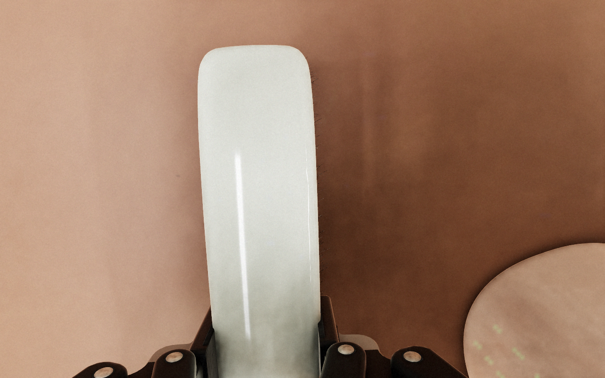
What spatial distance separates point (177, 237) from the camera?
0.214 meters

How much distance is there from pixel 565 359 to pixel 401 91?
0.451 feet

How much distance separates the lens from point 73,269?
0.217 m

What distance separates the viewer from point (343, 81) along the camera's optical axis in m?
0.200

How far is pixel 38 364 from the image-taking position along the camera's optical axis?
8.94 inches

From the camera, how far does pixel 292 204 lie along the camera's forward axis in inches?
4.94

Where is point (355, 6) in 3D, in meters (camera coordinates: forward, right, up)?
(0.193, 0.027, 0.092)

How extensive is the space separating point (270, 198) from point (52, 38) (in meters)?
0.158

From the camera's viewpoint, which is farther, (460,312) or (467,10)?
(460,312)

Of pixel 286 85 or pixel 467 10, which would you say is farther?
pixel 467 10

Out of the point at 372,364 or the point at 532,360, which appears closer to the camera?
the point at 372,364

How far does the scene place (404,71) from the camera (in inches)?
7.84

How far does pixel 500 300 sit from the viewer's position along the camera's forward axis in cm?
20.0

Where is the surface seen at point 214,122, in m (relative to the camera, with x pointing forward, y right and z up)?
(0.122, -0.028, 0.021)

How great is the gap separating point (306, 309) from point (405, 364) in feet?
0.125

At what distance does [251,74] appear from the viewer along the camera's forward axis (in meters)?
0.120

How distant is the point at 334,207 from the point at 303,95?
99mm
